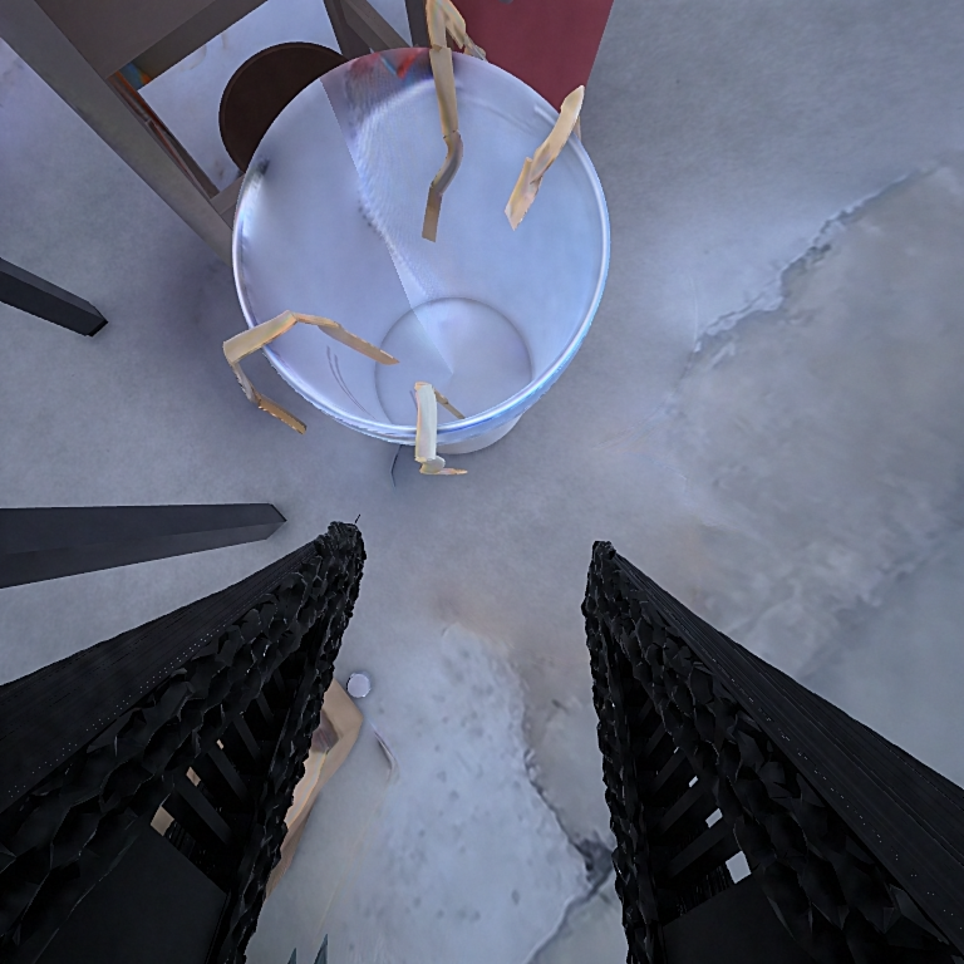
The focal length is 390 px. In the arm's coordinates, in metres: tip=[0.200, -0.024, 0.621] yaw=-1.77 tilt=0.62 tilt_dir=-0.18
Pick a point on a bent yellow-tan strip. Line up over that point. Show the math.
Bent yellow-tan strip: pixel (441, 54)
Going straight down, the gripper lands at: (481, 505)
Offset right in the picture ≈ -0.060 m
Offset up in the picture ≈ 0.355 m
Picture right, in the arm's axes = (cos(yaw), sin(yaw)) = (cos(-1.77), sin(-1.77)) = (-0.198, -0.980)
Picture up, in the arm's axes = (-sin(yaw), cos(yaw)) = (0.980, -0.198)
Move = offset right × picture right + offset up × picture up = -0.060 × (-0.198, -0.980) + 0.355 × (0.980, -0.198) = (0.360, -0.011) m
Target = tip + move = (0.200, -0.024) + (0.360, -0.011) = (0.560, -0.035) m
Distance to move = √(0.360² + (-0.011)²) = 0.360 m
Lined up before the move (within 0.02 m)? 0.360 ≥ 0.02, so no
